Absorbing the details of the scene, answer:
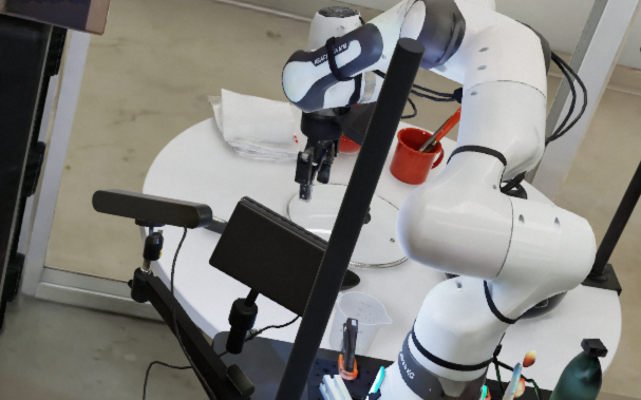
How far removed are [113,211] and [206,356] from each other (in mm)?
234

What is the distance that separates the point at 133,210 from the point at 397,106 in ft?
1.863

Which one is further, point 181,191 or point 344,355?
point 181,191

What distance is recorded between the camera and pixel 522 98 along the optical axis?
1.878m

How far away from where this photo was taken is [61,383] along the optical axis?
3248mm

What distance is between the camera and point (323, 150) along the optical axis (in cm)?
254.5

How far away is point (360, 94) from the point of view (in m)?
2.377

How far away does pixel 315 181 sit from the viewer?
2.822 meters

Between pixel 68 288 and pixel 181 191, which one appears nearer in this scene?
pixel 181 191

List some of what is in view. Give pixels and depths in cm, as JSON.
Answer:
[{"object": "red mug", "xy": [407, 163], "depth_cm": 287.5}, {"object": "folded white towels", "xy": [269, 119], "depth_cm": 286.4}, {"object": "bottle", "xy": [577, 375], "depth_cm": 203.5}, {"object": "white cloth napkins", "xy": [262, 151], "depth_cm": 282.6}]

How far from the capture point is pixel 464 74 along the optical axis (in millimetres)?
1989

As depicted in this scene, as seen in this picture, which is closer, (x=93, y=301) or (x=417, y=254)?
(x=417, y=254)

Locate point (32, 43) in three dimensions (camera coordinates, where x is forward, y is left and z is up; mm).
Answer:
(2648, 514, 279)

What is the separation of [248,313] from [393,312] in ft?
2.458

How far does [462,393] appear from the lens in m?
1.915

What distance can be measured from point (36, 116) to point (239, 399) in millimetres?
1334

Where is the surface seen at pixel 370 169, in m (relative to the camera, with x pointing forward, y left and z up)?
(1.499, -0.050, 0.031)

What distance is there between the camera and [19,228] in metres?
3.132
